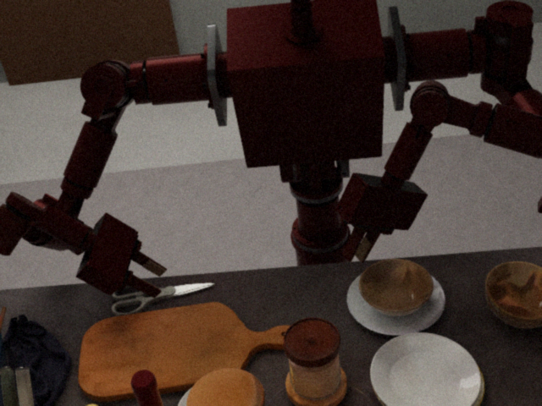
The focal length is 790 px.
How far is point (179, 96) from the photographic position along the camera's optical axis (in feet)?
5.027

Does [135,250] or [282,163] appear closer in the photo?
[135,250]

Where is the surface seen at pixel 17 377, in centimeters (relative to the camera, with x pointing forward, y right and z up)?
(107.4, -34.3, -23.7)

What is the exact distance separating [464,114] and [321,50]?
0.297 meters

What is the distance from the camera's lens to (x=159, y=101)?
5.063ft

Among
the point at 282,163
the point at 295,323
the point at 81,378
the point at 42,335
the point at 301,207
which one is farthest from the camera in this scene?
the point at 301,207

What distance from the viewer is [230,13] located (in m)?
1.512

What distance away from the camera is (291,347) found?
4.083ft

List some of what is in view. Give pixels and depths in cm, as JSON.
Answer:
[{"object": "brown bowl", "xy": [393, 279], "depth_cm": 147.3}, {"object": "kitchen shears", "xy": [125, 298], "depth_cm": 153.1}, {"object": "grey handled kitchen knife", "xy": [24, 394], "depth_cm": 106.8}]

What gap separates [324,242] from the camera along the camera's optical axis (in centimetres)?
187.4

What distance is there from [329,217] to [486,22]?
584 mm

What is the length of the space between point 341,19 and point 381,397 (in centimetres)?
68.5

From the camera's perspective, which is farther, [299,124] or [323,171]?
[323,171]

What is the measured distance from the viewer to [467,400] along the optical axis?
1.252 meters

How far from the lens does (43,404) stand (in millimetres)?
1353

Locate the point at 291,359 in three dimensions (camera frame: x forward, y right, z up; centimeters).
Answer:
(123.3, 3.2, -24.3)

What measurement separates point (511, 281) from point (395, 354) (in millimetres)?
264

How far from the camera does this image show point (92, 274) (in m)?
1.410
